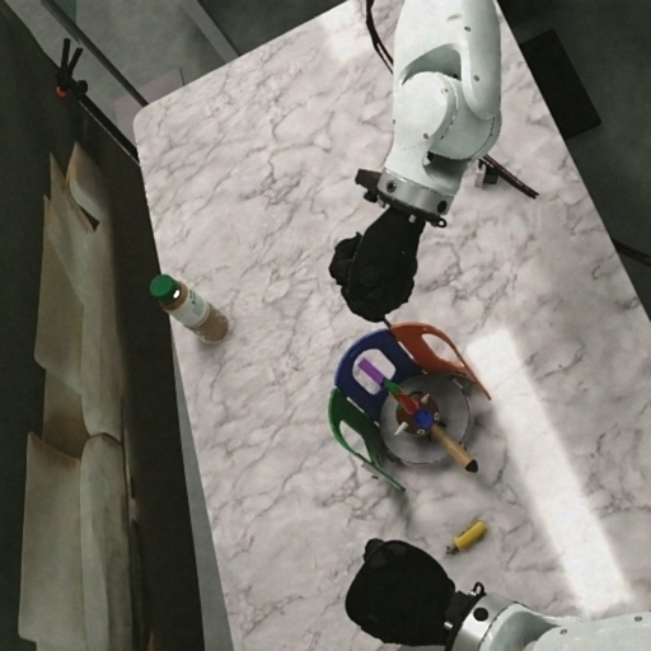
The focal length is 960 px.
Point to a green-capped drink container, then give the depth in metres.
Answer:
(200, 322), 1.491 metres

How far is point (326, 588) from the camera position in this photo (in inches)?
51.79

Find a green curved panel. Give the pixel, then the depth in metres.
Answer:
(341,403), 1.238 metres

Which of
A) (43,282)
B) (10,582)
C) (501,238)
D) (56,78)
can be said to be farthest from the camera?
(56,78)

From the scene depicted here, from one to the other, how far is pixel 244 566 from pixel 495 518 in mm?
371

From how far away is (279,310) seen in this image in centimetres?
153.0

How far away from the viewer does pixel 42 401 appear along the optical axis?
4.948 feet

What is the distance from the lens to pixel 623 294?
131.5cm

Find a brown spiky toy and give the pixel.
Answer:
[425, 404]

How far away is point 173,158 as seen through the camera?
1.758 metres

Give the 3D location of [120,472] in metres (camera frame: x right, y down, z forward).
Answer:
(-0.358, 0.256, 1.667)

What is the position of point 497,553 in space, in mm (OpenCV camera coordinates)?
(224, 297, 1242)

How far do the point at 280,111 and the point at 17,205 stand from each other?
48.3cm

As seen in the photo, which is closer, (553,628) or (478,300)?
(553,628)

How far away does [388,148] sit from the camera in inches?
61.94

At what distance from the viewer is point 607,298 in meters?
1.322

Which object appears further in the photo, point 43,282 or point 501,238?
point 43,282

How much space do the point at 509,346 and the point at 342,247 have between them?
0.413m

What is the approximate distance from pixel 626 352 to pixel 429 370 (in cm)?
26.7

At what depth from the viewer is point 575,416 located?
1.274 meters
